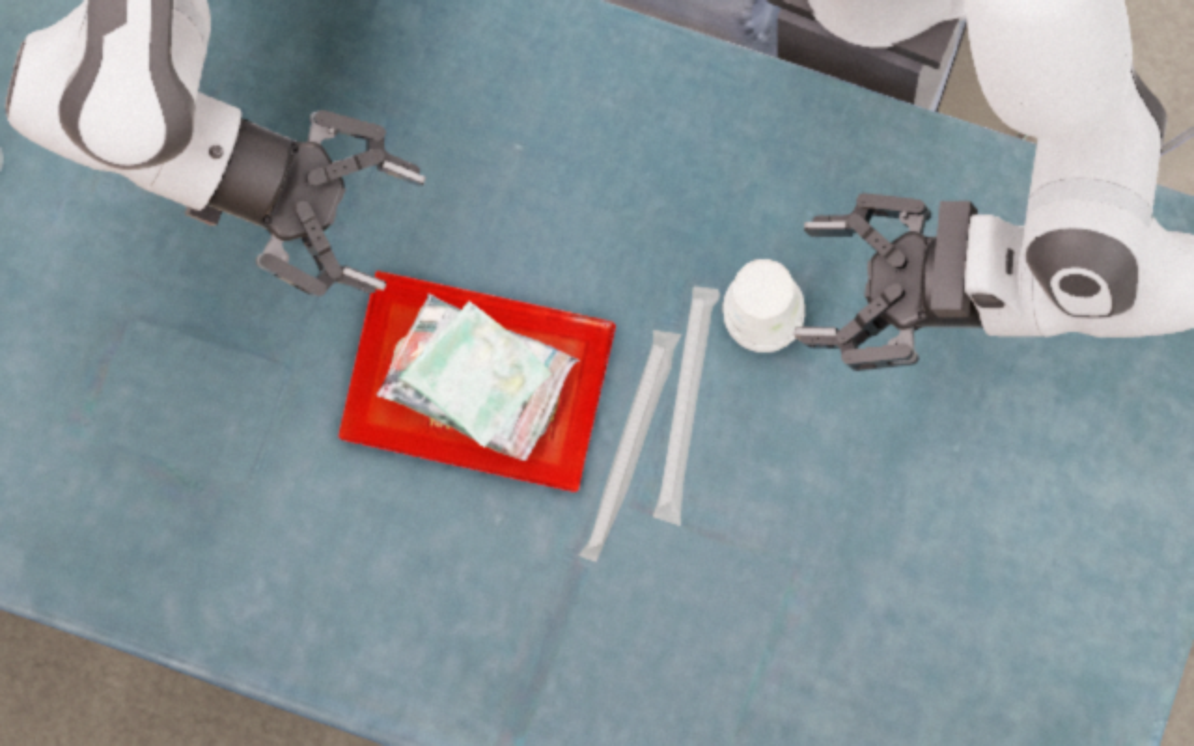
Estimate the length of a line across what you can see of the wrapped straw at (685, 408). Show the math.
Physical span ≈ 21.5 cm
Edges: (666, 522), (706, 287)
Span in the image = √((706 - 666)² + (522 - 287)²) = 238 px
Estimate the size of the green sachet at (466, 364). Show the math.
Physical span ≈ 9.7 cm
Edges: (436, 337), (515, 410)
Span in the image = √((515 - 436)² + (410 - 337)²) = 108 px
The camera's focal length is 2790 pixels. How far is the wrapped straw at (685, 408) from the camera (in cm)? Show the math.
Distance from the camera = focal length · physical span / span in the image = 2790 · 21.5 / 238 = 252.0 cm
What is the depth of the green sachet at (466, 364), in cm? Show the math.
Distance from the camera = focal length · physical span / span in the image = 2790 · 9.7 / 108 = 250.6 cm
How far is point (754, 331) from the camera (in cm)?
243.9
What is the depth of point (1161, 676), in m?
2.425
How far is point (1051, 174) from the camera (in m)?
2.165
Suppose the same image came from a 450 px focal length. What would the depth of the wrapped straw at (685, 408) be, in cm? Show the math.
Distance from the camera = focal length · physical span / span in the image = 450 · 21.5 / 238 = 40.7 cm
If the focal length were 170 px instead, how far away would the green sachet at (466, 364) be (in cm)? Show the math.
Distance from the camera = focal length · physical span / span in the image = 170 · 9.7 / 108 = 15.3 cm
